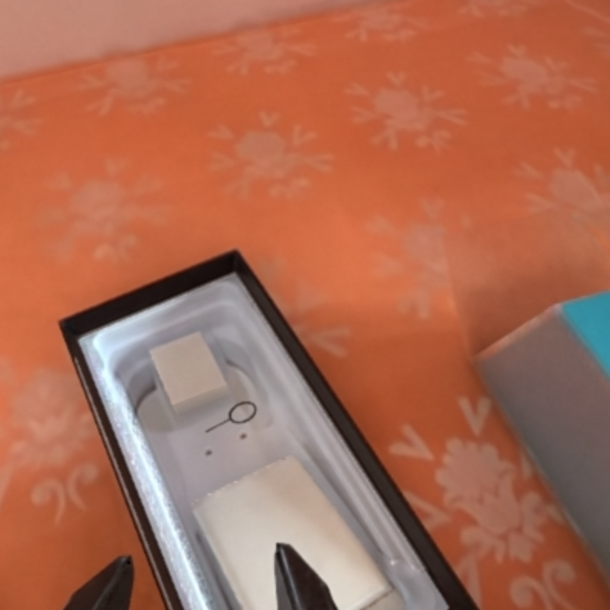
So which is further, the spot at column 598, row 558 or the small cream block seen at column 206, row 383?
the spot at column 598, row 558
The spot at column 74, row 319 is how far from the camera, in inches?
5.7 in
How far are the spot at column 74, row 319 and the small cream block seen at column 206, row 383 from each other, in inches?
2.7 in
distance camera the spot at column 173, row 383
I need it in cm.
15.2 cm
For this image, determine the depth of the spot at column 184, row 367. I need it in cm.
15.8 cm
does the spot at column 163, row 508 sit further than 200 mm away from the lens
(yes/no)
no
